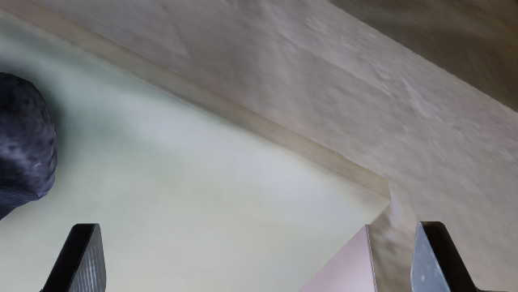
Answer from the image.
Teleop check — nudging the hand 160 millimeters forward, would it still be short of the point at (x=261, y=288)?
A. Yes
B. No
B. No
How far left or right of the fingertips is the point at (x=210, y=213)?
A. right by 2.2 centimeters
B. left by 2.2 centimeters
B. left by 2.2 centimeters
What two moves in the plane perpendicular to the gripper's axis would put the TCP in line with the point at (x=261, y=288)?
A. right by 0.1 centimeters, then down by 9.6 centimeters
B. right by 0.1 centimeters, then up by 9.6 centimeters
A. right by 0.1 centimeters, then down by 9.6 centimeters
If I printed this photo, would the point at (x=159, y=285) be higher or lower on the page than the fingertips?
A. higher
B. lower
B. lower
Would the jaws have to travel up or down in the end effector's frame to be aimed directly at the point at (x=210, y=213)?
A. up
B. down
B. down
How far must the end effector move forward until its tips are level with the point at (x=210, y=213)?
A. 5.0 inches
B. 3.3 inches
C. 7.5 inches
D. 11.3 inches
B. 3.3 inches
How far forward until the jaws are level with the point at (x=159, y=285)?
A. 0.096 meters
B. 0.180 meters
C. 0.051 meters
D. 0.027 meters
A. 0.096 meters
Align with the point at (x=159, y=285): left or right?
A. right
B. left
B. left
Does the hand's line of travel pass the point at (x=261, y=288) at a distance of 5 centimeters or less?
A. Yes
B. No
B. No
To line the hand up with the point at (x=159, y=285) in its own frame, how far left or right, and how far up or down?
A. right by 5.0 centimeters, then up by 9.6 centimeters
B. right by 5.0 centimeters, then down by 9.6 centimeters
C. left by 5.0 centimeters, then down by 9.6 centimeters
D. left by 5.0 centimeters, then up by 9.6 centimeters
C. left by 5.0 centimeters, then down by 9.6 centimeters
